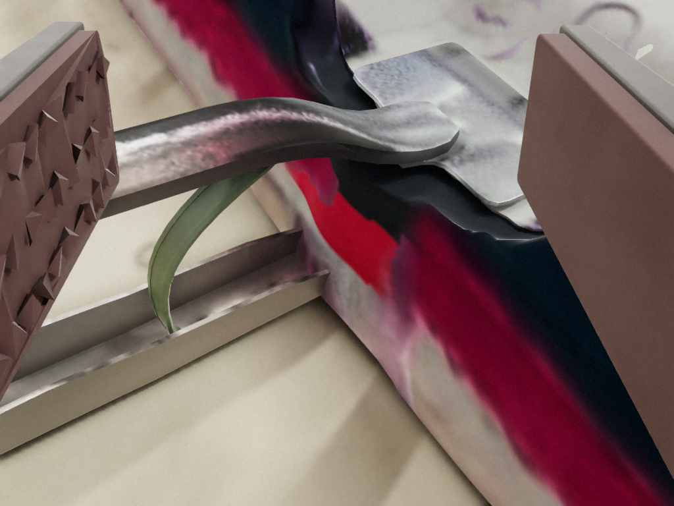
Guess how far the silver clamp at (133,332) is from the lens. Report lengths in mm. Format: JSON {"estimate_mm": 172}
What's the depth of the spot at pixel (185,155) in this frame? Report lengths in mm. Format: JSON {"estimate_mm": 127}
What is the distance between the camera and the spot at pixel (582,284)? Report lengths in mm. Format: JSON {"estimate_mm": 74}
